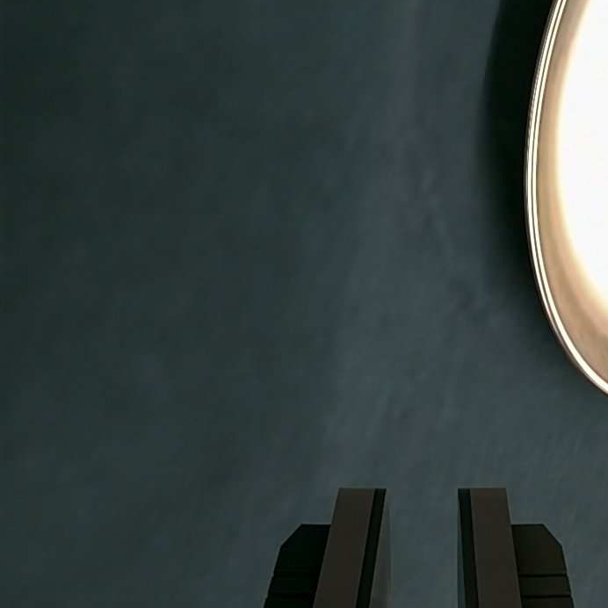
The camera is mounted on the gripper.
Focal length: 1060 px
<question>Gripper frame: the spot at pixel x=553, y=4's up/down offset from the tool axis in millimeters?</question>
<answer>68 up</answer>
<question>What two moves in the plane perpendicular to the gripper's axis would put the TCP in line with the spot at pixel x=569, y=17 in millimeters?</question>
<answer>27 right and 63 up</answer>
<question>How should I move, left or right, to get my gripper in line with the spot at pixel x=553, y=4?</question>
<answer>right</answer>
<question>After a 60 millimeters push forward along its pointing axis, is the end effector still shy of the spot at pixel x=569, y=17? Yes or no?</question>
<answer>Yes.</answer>
